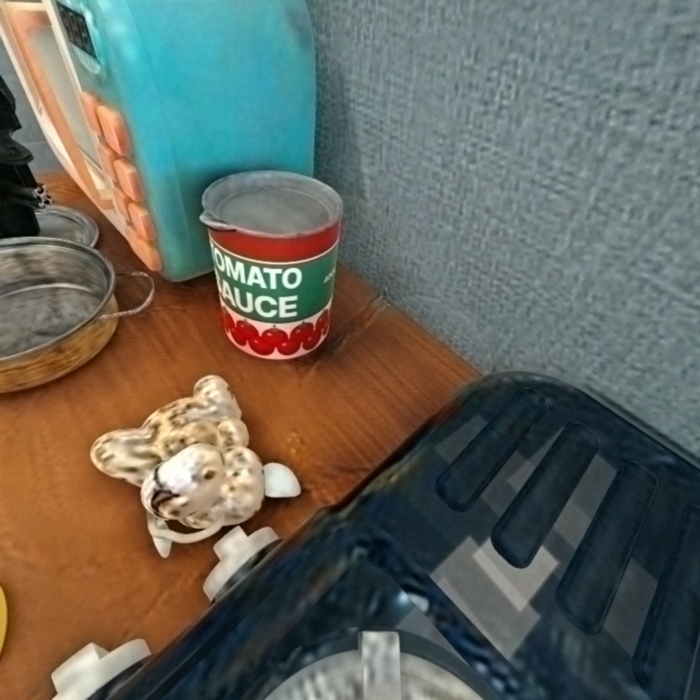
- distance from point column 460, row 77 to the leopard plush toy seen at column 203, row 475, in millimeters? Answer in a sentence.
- I'd say 204 mm.
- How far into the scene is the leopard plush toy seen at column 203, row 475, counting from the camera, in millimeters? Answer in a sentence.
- Its depth is about 134 mm.
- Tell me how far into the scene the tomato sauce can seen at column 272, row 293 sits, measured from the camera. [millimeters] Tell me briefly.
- 182 mm or so.
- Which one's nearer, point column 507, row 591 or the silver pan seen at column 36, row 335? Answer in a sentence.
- That's point column 507, row 591.
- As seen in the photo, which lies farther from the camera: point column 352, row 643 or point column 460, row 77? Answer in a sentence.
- Point column 460, row 77 is farther.
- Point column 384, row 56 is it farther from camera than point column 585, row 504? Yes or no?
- Yes.
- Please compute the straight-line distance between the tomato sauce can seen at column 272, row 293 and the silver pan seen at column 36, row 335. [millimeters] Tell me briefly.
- About 140 mm.
